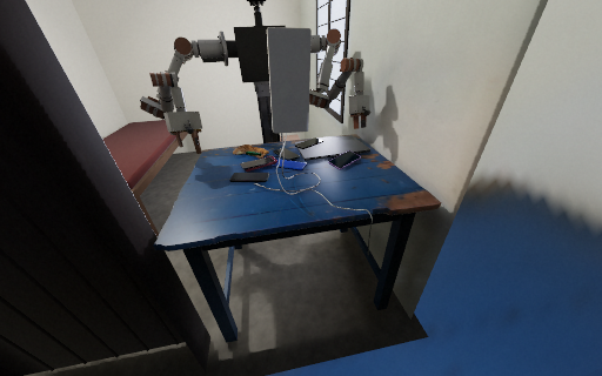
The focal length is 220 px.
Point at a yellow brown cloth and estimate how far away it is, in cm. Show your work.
Pixel: (251, 148)
Edges: (236, 148), (267, 153)
Apparent size = √((267 − 236)² + (153 − 148)²) = 31 px
Physical size ≈ 18.2 cm
Depth = focal length × physical size ÷ apparent size = 220 × 18.2 ÷ 31 = 129.2 cm
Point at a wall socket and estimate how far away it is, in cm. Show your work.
Pixel: (296, 46)
Edges: (269, 79), (310, 79)
Apparent size = 310 − 269 = 41 px
Physical size ≈ 8.8 cm
Depth = focal length × physical size ÷ apparent size = 220 × 8.8 ÷ 41 = 47.2 cm
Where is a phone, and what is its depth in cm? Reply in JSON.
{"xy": [342, 160], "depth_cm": 108.6}
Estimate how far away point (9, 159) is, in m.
0.563
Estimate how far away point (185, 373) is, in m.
1.031
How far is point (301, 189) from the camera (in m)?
0.892
